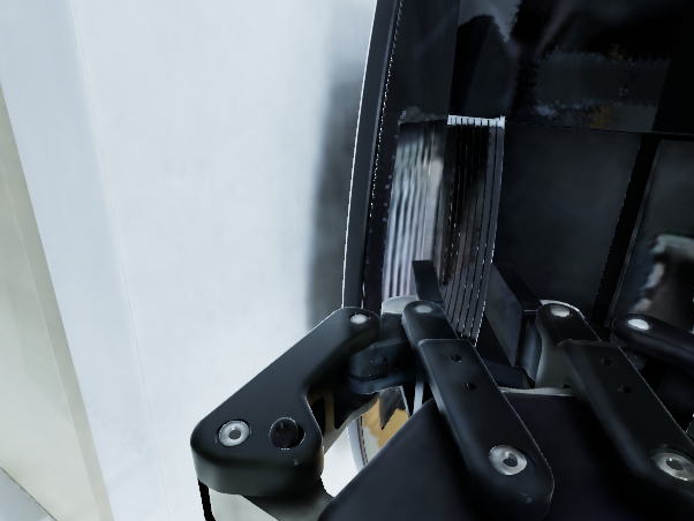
[request] Pixel (34, 481) farther than pixel (558, 21) by, in metres?
[reply] Looks like 0.112 meters.
[request] What is the true 3D distance from the slatted grate at (500, 128) to pixel (558, 21), in metres?
[reply] Just about 0.049 meters.
[request] Work out whether the slatted grate at (500, 128) or pixel (114, 44) is the more distant one.
[reply] It's the slatted grate at (500, 128).
[request] Please report the distance between the lens and pixel (75, 128). In metres, please.
[reply] 0.116 meters from the camera.
[request] Which is nearest the camera out of pixel (40, 114) and pixel (661, 259)?
[reply] The nearer one is pixel (40, 114).
